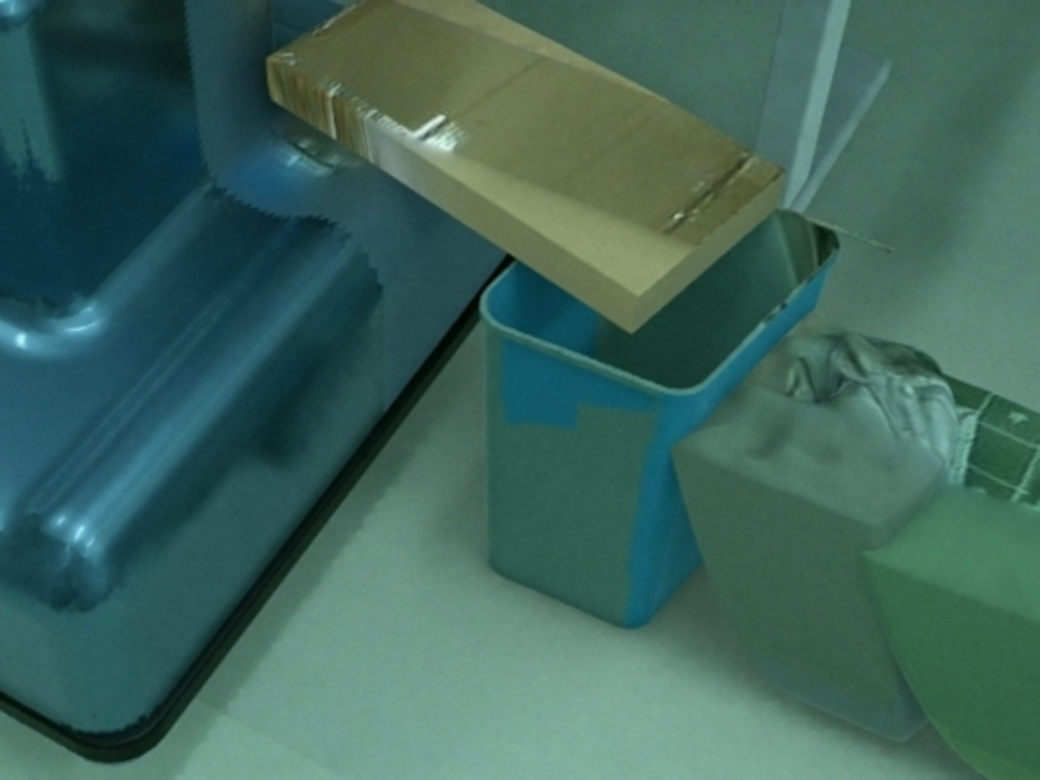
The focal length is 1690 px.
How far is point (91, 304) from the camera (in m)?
1.361
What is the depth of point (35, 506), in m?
1.237
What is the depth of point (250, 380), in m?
1.320
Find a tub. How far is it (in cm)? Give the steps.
Position in the image: (768, 470)
Edges: (486, 439), (942, 483)
Apparent size = √((942 - 486)² + (483 - 439)²) = 458 px
True size ≈ 37.2 cm
Depth = focal length · true size / apparent size = 1690 · 37.2 / 458 = 137.3 cm
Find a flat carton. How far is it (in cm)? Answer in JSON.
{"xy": [652, 188], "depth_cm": 137.1}
